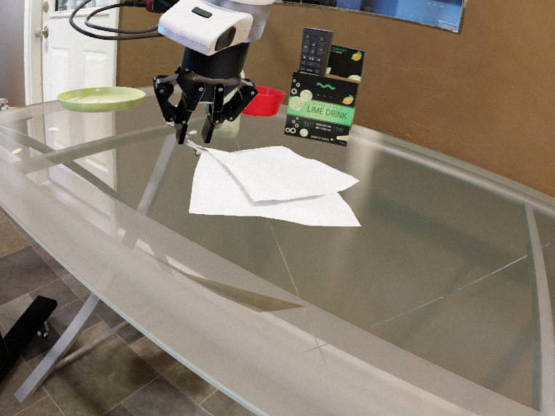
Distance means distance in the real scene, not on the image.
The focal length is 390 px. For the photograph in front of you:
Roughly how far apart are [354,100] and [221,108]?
24.3cm

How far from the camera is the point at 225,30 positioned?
340 mm

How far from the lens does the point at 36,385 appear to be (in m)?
0.83

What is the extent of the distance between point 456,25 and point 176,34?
0.62m

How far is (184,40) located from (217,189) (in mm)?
150

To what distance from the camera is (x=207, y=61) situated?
0.40m

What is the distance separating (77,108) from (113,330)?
72.6 cm

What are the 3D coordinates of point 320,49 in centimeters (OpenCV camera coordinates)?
(7.2, -26.1, 59.7)

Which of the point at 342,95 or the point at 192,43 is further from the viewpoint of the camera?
the point at 342,95

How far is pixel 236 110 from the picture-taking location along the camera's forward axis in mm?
501

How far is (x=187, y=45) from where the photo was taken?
33.9cm

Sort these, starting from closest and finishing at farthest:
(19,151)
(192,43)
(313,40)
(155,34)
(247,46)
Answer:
(192,43), (155,34), (247,46), (19,151), (313,40)

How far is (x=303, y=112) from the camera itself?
0.64 metres

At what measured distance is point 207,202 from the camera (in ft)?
1.20

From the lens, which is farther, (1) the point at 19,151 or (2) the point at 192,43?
(1) the point at 19,151

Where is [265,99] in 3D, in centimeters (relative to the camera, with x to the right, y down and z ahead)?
(-2.3, -21.1, 72.8)

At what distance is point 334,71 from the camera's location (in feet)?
2.13
